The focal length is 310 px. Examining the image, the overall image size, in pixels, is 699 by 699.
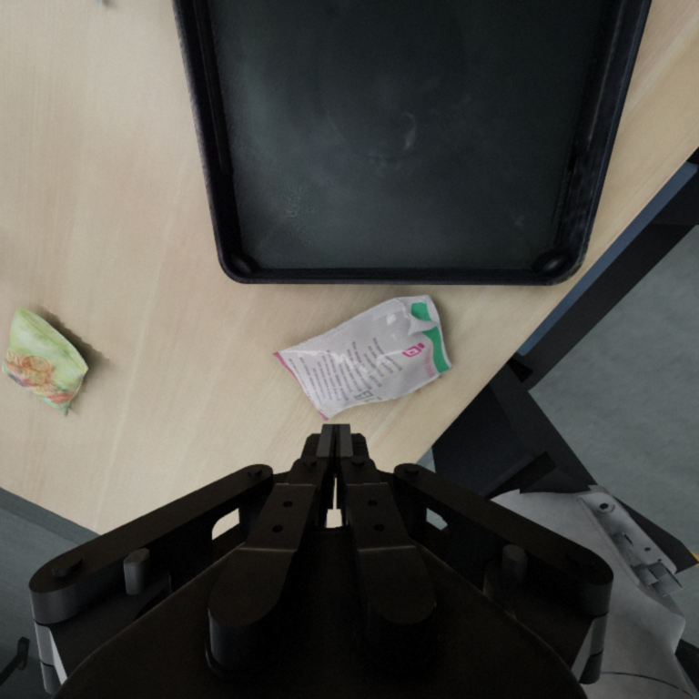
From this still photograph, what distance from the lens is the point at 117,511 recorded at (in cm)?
47.6

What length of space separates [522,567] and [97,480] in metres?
0.58

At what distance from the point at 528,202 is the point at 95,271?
0.41m

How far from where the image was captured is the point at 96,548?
71 mm

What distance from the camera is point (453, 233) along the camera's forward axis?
0.25m

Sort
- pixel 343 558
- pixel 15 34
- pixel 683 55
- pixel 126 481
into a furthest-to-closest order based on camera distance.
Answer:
pixel 126 481 > pixel 15 34 > pixel 683 55 > pixel 343 558

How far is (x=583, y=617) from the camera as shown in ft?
0.21

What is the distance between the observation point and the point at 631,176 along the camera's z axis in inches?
8.83

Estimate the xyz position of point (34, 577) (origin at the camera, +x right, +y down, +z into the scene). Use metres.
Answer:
(-0.065, 0.047, 0.063)

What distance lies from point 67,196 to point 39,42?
0.365ft

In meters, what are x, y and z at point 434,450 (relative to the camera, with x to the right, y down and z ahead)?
(0.139, 0.165, 0.500)

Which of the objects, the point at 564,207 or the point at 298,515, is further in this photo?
the point at 564,207

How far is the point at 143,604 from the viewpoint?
0.215 feet

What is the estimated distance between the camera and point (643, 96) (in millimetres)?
206

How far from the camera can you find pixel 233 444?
38.6 cm

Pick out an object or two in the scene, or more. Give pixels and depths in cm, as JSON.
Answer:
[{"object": "green snack bag", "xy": [65, 368], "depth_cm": 34.8}]

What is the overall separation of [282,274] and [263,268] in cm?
3.1

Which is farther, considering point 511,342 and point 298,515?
point 511,342
